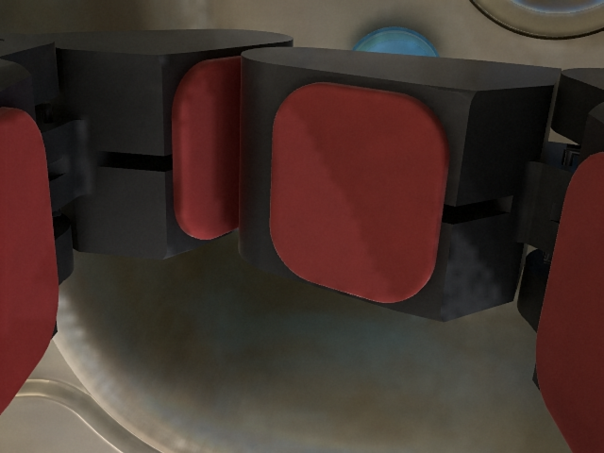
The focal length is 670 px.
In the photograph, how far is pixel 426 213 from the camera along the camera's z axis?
102 millimetres

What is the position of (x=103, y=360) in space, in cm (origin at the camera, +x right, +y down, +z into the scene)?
(-6.3, 4.2, 21.3)

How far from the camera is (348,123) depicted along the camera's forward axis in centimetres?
10.3

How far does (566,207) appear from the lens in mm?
82

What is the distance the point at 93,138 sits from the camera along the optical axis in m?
0.119

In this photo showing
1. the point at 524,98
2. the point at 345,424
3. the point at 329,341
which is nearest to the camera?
the point at 524,98

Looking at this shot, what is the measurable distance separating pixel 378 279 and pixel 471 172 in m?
0.023

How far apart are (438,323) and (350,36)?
0.146m

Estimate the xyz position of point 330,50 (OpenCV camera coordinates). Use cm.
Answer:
(0.6, -3.4, 12.9)

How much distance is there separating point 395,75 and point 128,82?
0.148ft

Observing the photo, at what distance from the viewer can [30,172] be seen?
0.275 feet

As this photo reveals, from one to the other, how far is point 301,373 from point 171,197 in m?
0.157

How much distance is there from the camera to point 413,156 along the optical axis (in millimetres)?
100

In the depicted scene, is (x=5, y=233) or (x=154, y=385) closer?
(x=5, y=233)

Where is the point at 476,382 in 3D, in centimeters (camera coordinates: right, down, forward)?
(6.8, 6.1, 26.2)

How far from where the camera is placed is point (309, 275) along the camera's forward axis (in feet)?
0.381

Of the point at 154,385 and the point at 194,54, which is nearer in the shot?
the point at 194,54

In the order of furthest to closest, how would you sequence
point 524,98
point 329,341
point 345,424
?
point 329,341 → point 345,424 → point 524,98

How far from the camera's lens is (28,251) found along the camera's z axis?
0.085 m

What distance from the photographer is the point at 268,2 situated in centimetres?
32.9

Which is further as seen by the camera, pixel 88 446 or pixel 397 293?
pixel 88 446

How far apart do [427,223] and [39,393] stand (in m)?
0.157
